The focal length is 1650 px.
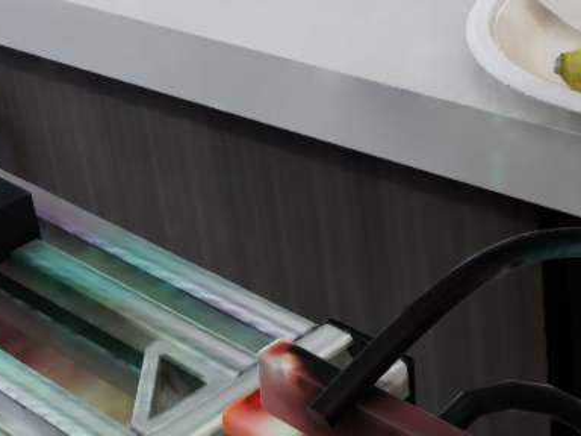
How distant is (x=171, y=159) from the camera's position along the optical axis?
927 mm

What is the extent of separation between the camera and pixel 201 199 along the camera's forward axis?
3.034 feet

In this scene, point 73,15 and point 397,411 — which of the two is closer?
point 397,411

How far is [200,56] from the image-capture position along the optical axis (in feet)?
2.78

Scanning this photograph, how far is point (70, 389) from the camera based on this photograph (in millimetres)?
591

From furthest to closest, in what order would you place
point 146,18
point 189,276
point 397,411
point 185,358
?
1. point 146,18
2. point 189,276
3. point 185,358
4. point 397,411

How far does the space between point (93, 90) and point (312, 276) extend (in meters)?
0.17

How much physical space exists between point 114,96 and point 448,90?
0.25 m

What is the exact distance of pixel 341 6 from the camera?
84.8cm

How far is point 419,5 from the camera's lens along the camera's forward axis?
83.7 cm

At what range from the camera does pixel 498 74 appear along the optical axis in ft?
2.34

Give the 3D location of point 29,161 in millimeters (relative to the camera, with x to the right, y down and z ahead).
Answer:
(-163, -35, 1030)

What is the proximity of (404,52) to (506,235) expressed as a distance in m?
0.10

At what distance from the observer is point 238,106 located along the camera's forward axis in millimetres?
846

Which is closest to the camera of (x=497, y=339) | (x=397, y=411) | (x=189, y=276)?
(x=397, y=411)

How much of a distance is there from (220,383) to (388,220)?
0.32m

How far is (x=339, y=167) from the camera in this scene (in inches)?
32.76

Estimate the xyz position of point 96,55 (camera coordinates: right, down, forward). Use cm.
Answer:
(-10.7, -9.0, 90.9)

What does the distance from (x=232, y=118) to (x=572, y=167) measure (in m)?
0.23

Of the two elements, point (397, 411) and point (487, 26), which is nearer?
point (397, 411)

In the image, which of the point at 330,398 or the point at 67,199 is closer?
the point at 330,398

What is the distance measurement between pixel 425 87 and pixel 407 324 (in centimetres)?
31.8

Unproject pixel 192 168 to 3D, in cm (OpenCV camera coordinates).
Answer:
(-5.4, -2.7, 91.7)
